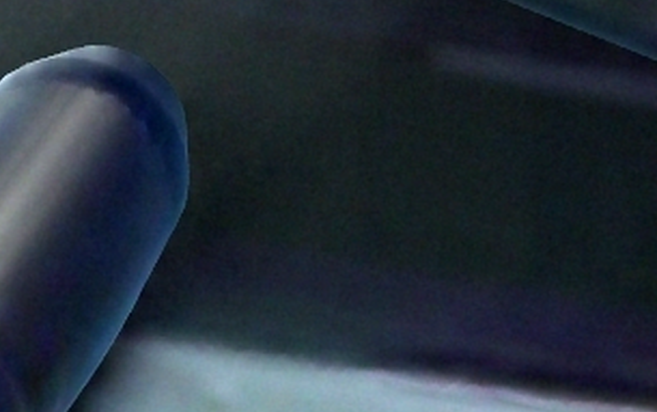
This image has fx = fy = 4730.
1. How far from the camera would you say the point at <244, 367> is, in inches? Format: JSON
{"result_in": 21.2}
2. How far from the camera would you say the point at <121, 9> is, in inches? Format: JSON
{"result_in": 24.1}
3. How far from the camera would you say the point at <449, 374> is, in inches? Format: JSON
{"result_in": 21.3}
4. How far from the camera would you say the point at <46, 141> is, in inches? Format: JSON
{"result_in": 20.7}
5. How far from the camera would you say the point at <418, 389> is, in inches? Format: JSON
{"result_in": 21.2}
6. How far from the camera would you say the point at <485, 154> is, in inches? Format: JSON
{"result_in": 23.1}
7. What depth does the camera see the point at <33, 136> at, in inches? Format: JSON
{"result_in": 20.7}
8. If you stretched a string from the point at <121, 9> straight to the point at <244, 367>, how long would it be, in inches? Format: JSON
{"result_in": 3.5}
